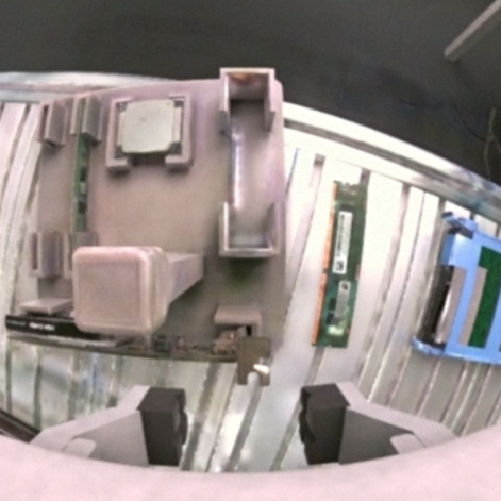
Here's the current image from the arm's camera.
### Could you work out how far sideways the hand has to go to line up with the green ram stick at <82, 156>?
Roughly 12.2 centimetres left for the green ram stick at <82, 156>.

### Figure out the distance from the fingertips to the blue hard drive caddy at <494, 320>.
The gap is 26.5 centimetres.

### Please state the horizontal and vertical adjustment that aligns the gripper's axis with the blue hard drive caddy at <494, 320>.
In the gripper frame, pointing the fingers straight at the blue hard drive caddy at <494, 320> calls for a shift of 22.9 centimetres right and 1.9 centimetres down.

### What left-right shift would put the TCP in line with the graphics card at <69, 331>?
Estimate: 9.8 centimetres left.

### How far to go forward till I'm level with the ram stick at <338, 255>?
About 15.3 centimetres along the axis.

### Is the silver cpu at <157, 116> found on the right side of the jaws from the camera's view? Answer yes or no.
no

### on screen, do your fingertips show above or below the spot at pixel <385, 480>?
In the picture, the fingertips are above the spot at pixel <385, 480>.

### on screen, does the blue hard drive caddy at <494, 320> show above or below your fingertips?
The blue hard drive caddy at <494, 320> appears above the fingertips in the camera image.

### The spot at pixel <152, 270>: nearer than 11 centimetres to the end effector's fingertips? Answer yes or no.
yes

